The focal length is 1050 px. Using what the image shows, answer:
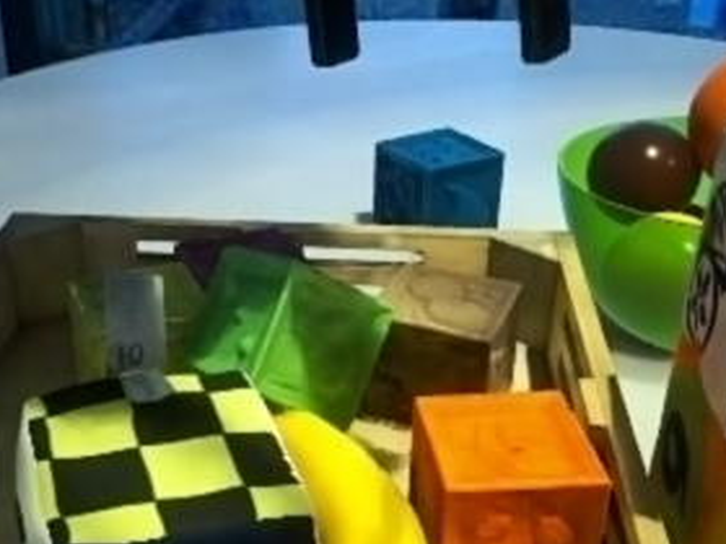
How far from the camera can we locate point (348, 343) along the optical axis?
1.357ft

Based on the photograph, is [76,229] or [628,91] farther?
[628,91]

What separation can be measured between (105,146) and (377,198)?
246 millimetres

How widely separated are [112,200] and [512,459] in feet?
1.33

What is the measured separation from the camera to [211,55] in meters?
1.01

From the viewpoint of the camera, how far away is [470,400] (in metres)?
0.38

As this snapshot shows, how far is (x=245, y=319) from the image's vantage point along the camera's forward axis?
0.41 m

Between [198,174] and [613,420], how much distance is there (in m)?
0.42

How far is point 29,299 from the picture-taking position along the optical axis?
0.52 m

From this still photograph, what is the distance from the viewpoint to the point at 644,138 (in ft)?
1.74

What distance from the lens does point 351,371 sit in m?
0.42

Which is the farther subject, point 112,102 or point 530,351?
point 112,102

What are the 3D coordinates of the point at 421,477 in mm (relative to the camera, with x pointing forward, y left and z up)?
(370, -20, -72)

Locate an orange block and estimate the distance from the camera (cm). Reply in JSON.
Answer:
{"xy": [509, 527], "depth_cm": 34.3}

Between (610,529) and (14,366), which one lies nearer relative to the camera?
(610,529)

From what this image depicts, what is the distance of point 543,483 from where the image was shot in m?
0.34

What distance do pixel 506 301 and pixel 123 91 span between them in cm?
55.2

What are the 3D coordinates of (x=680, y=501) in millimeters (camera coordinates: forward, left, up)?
(355, -103, -75)
